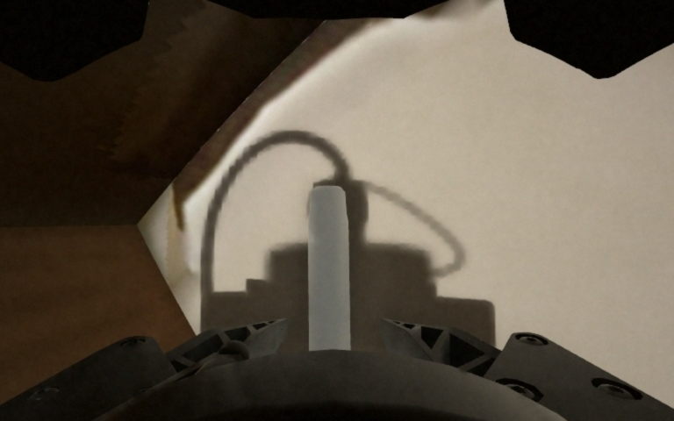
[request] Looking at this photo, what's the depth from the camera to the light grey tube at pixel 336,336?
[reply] 113 millimetres
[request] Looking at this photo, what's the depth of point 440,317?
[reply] 131 millimetres
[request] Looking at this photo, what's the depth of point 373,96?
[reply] 145 millimetres
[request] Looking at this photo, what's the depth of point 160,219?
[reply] 157 millimetres
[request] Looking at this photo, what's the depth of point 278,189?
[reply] 148 millimetres
